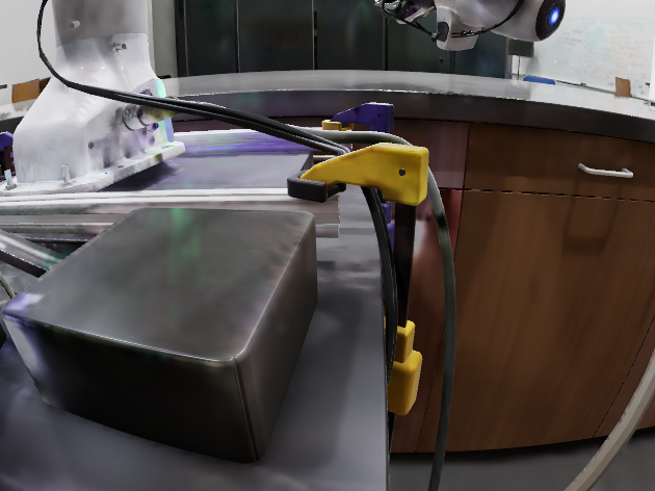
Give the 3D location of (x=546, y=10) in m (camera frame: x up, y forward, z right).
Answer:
(0.263, 0.371, 0.251)

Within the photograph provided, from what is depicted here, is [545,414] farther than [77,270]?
Yes

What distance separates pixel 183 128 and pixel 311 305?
524mm

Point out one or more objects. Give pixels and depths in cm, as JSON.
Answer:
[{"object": "door", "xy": [569, 349], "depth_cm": 76.1}]

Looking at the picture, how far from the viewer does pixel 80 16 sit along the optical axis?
0.318 metres

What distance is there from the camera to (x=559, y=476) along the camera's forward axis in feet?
2.897

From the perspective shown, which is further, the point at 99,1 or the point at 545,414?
the point at 545,414

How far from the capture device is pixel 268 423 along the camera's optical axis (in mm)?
139

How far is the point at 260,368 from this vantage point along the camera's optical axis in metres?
0.127

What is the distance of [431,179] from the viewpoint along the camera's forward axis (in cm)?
32.6

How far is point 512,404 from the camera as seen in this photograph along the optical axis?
0.839m

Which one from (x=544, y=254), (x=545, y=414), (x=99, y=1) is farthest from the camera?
(x=545, y=414)

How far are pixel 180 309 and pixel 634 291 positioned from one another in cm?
88.8

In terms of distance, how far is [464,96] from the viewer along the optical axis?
0.552 meters

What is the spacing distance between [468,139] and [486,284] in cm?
26.5

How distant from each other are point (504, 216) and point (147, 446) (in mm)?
643

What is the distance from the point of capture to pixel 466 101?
0.555m

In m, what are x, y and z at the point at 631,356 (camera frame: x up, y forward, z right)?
(-0.265, 0.763, 0.713)
